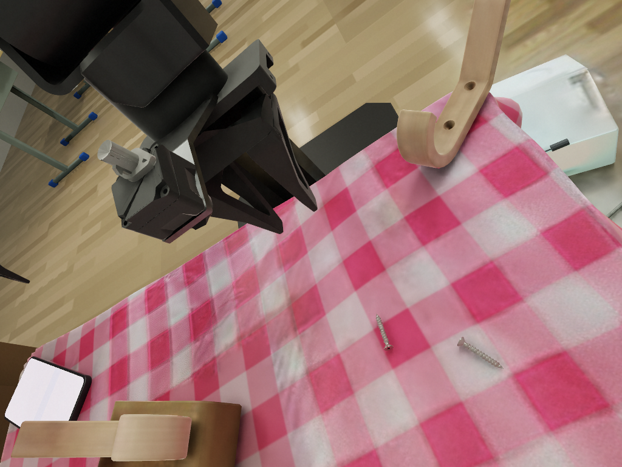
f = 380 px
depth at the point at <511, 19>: 1.300m
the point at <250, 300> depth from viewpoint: 0.344m
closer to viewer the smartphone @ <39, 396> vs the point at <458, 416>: The point at <458, 416>
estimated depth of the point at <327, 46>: 1.842m
